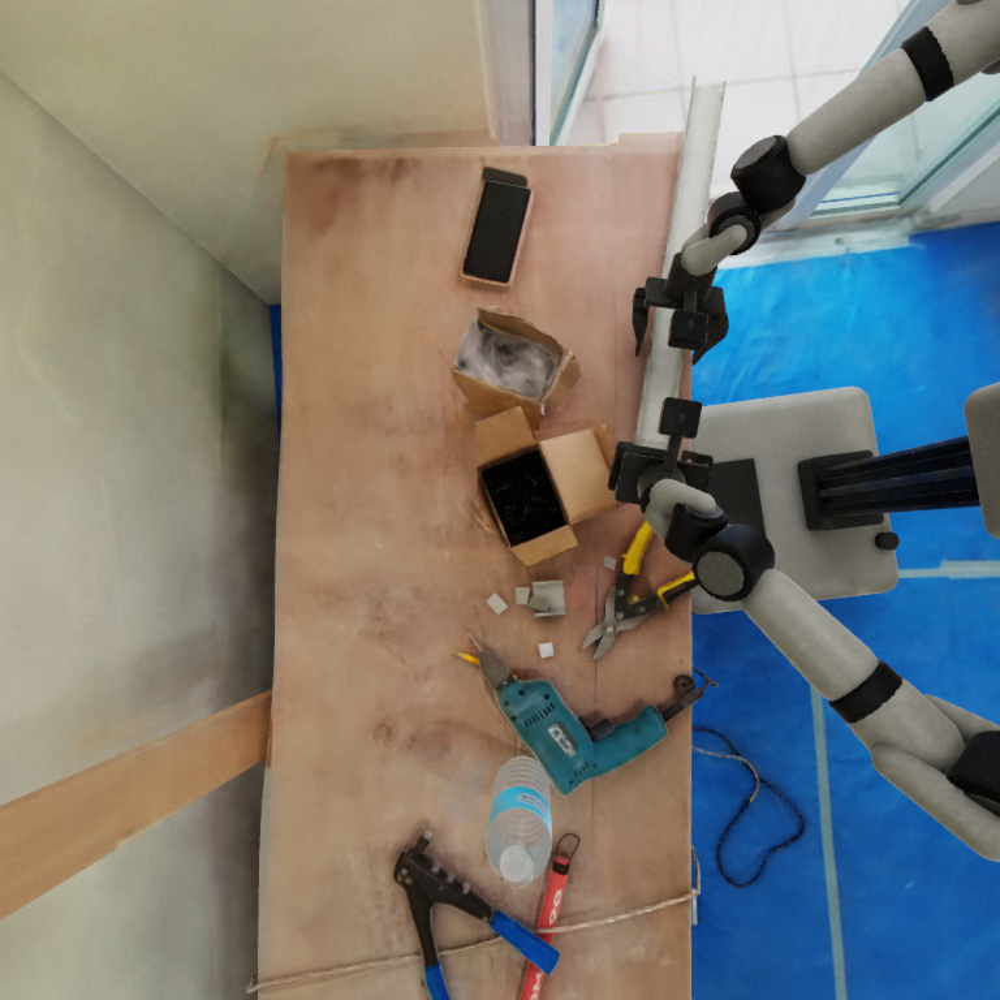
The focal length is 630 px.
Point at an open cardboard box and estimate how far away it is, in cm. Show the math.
Position in the image: (581, 481)
Endpoints: (519, 406), (572, 548)
Size in pixels = √((572 - 519)² + (548 - 406)²) = 152 px
Physical size ≈ 19.9 cm
Depth = focal length · physical size / size in pixels = 630 · 19.9 / 152 = 82.5 cm
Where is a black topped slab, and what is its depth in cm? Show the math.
Position in the image: (495, 203)
Endpoints: (484, 286), (510, 184)
Size in pixels = √((510 - 484)² + (286 - 184)²) = 105 px
Physical size ≈ 16.0 cm
Depth = focal length · physical size / size in pixels = 630 · 16.0 / 105 = 96.0 cm
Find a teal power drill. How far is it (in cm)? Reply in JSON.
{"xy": [556, 751], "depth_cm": 84.4}
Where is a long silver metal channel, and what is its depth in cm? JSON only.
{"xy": [685, 201], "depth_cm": 95.0}
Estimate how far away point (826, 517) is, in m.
1.325
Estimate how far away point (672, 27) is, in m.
1.738
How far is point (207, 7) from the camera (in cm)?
78.4
